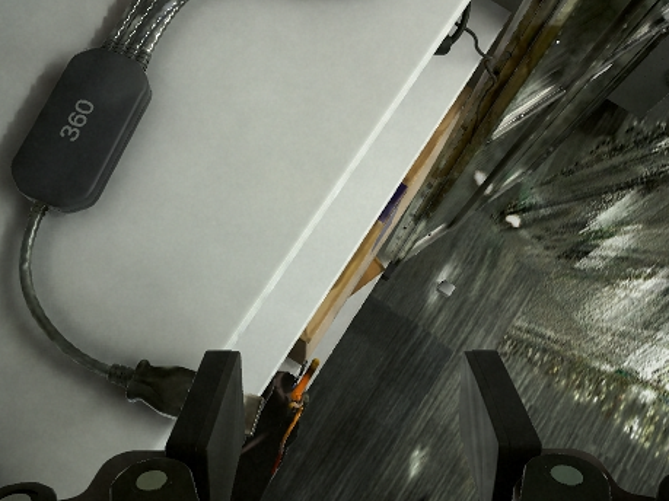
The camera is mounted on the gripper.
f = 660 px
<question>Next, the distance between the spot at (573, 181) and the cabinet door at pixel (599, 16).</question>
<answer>112.6 cm.</answer>
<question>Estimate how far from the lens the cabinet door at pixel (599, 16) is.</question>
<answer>65.6 cm.</answer>
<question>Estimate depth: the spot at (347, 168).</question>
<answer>22.8 cm.</answer>
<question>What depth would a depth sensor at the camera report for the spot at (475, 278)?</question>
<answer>164.2 cm.</answer>
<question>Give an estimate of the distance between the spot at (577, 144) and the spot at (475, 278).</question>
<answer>47.3 cm.</answer>
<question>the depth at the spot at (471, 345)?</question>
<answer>160.0 cm.</answer>
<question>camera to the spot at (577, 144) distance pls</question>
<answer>174.8 cm.</answer>
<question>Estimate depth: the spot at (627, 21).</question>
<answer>70.5 cm.</answer>
